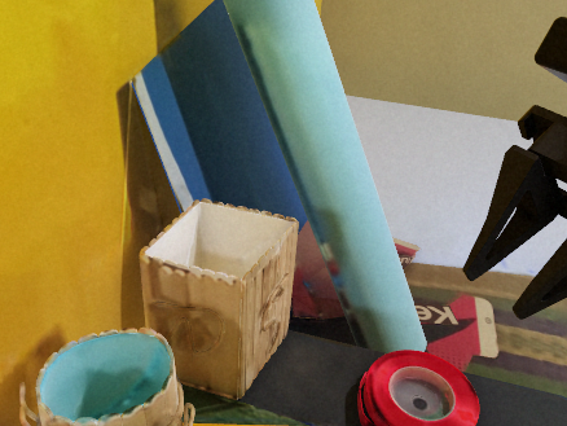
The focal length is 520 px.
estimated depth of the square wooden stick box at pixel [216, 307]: 15.3 in
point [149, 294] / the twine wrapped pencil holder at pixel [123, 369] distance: 3.3 in
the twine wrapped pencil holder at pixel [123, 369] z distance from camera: 12.8 in
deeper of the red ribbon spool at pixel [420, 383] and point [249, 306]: the red ribbon spool at pixel [420, 383]
